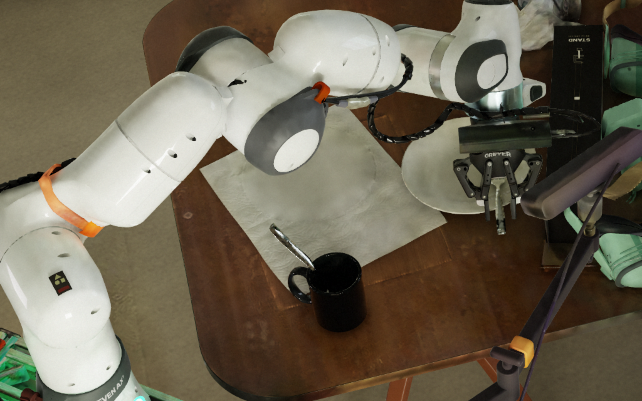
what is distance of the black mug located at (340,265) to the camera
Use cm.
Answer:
217 centimeters
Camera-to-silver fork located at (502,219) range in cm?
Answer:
224 centimeters
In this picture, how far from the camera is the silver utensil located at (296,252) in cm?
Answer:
213 centimeters
